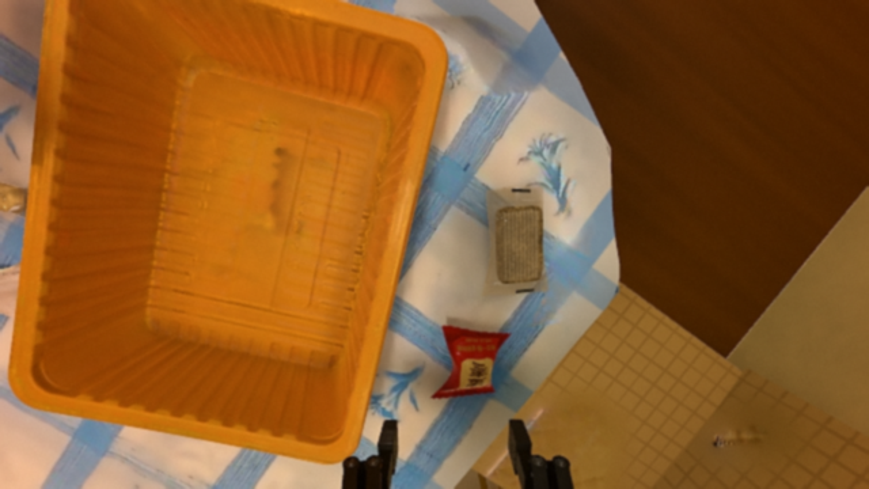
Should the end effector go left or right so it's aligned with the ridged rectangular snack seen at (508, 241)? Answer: right
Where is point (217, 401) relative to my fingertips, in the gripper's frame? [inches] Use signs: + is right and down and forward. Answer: [-6.2, +0.6, +2.0]
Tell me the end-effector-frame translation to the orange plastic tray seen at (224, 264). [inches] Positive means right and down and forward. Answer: [-6.9, -2.7, +3.9]
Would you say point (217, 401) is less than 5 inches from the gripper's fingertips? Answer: No.
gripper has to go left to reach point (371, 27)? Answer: Yes.
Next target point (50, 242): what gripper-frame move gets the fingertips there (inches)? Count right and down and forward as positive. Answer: [-9.3, -3.8, +1.5]
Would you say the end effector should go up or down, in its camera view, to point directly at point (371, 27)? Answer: up
